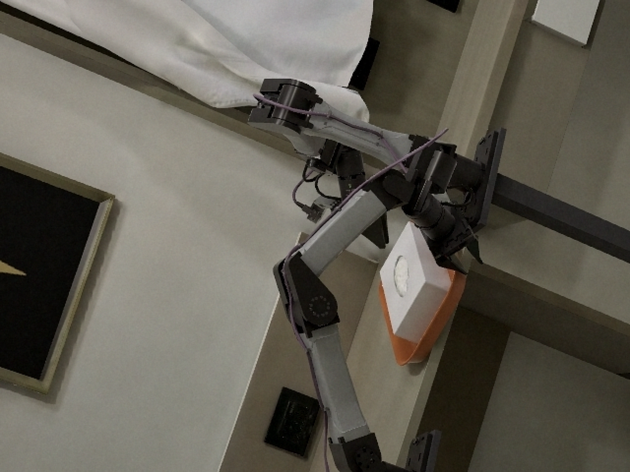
pixel 271,307 observed depth ... 3.4 meters
deeper object, pixel 324,370 vs the black wall socket at 306,428 ... The black wall socket at 306,428
spatial distance the black wall socket at 306,428 to pixel 271,307 ... 0.3 meters
spatial distance pixel 495,468 to pixel 626,79 ... 1.0 meters
Distance (pixel 324,370, pixel 497,57) ... 1.0 meters
line length pixel 523,415 to pixel 124,415 ... 0.9 meters
camera-to-pixel 124,415 distance ... 3.3 meters
depth at pixel 523,415 ... 3.5 meters
